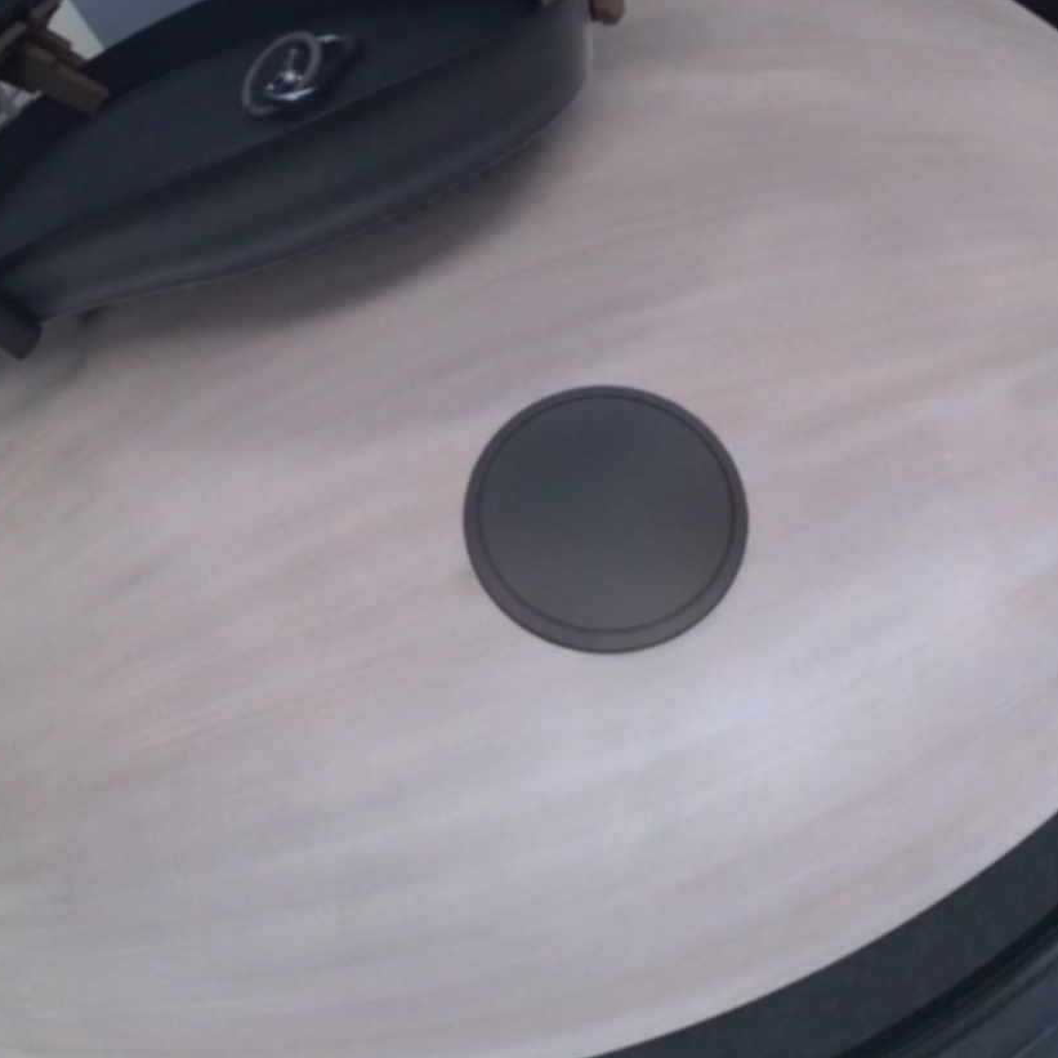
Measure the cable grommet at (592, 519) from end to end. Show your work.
Real span ≈ 4.9 cm
Opposite edges: (462, 519), (748, 519)
Span in the image = 748 - 462 = 286 px
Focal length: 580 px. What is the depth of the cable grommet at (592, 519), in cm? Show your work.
Distance = focal length * real span / span in the image = 580 * 4.9 / 286 = 9.9 cm
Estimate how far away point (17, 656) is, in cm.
11.5
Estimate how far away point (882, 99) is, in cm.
11.8
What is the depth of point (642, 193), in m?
0.116
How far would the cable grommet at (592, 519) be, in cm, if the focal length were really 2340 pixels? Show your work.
Distance = focal length * real span / span in the image = 2340 * 4.9 / 286 = 40.1 cm
